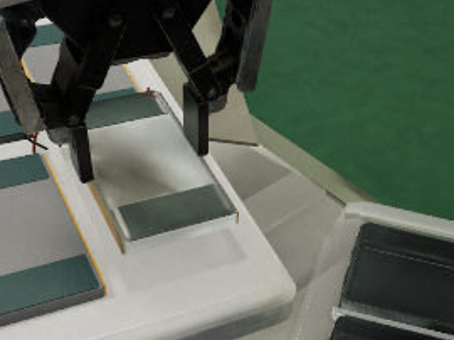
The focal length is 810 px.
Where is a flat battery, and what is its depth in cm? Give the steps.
Location: (168, 180)
Edge pixels: (94, 198), (193, 149)
Apparent size = √((193 - 94)² + (198 - 149)²) = 110 px
Physical size ≈ 6.4 cm
Depth = focal length × physical size / apparent size = 810 × 6.4 / 110 = 47.1 cm
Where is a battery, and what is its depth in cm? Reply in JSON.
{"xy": [19, 199], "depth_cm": 46.4}
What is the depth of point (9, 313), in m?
0.409
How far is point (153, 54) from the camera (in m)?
0.398
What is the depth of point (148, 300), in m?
0.428
